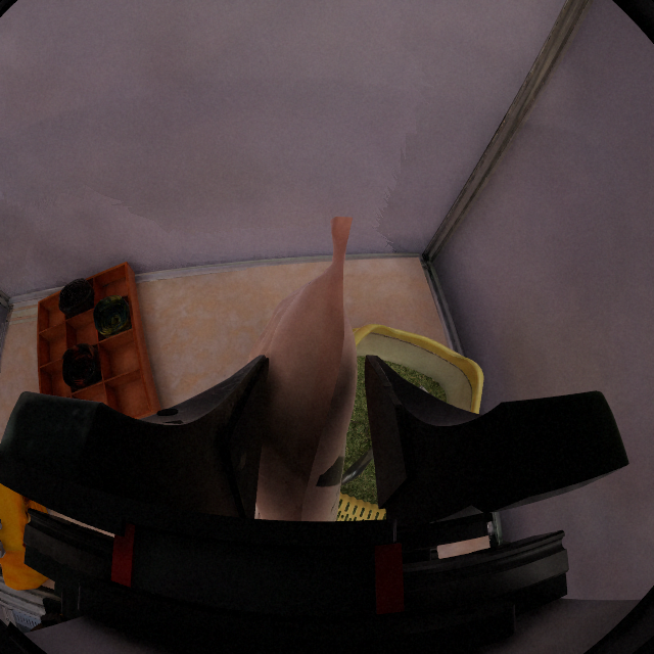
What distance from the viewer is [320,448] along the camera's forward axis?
0.437 feet

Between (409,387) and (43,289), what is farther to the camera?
(43,289)

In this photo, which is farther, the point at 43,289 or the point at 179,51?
the point at 43,289

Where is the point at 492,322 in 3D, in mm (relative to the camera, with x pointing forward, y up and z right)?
(606, 10, 346)

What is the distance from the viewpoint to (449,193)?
1.935 ft

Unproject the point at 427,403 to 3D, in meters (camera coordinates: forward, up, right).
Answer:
(0.086, -0.022, 0.029)

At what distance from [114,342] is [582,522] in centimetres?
93.3

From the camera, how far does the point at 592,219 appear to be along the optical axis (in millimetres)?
330

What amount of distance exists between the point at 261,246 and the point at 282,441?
1.992 ft

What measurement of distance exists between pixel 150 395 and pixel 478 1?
0.81 metres

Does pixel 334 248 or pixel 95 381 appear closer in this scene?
pixel 334 248

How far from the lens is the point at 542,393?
46.9cm

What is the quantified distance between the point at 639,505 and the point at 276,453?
20.27 inches

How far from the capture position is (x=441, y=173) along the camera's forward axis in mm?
535

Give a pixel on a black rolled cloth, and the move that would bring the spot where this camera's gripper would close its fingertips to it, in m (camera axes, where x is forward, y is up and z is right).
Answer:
(78, 298), offset (0.380, 0.070, -0.519)

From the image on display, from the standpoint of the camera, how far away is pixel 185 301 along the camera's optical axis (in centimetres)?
63.5

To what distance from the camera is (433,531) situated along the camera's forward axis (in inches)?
2.62

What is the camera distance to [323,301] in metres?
0.11
